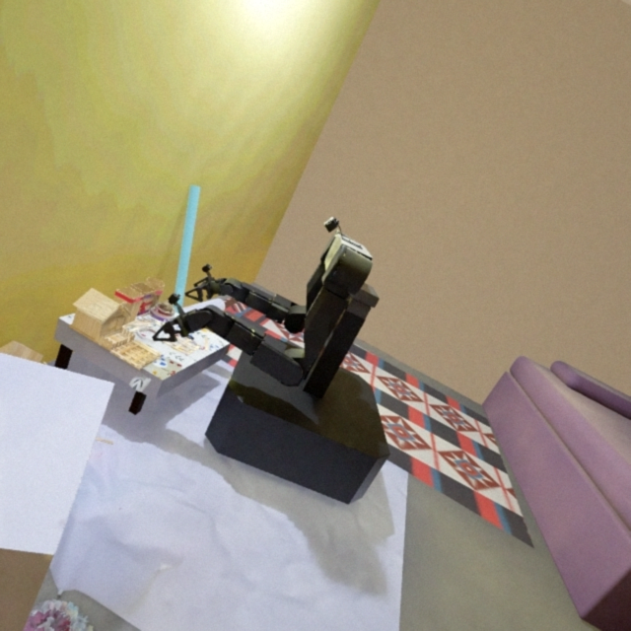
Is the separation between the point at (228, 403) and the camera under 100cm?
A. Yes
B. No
B

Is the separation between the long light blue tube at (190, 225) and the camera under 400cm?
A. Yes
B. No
A

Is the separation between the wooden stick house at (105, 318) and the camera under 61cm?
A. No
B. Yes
A

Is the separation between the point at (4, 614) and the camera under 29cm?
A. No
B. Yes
A

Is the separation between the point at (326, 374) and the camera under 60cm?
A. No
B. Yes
A

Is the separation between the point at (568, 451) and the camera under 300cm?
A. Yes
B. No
A

